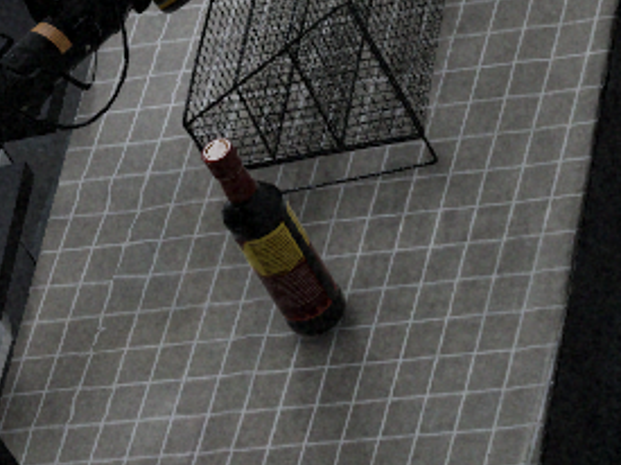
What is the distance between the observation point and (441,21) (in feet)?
15.119

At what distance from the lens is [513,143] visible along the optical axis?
4513 millimetres

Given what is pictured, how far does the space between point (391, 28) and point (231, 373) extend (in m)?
0.372

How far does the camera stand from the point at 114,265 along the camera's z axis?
463.3cm

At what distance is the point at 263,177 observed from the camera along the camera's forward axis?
462.9 cm

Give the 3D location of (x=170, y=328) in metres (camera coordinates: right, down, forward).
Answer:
(-0.139, 0.095, 4.536)

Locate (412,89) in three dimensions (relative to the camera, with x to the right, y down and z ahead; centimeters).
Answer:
(10.3, -14.5, 462.7)

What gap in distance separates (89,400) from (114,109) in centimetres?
40.8

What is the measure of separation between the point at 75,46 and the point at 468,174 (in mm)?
411

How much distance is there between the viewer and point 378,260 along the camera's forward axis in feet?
14.697

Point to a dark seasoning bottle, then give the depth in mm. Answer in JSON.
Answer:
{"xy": [254, 208], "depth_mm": 4331}

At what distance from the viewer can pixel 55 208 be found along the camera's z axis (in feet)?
15.515

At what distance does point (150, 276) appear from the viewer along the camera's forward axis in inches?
181.09

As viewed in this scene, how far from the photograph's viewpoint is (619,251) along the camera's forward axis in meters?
4.478

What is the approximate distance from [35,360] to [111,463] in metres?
0.193
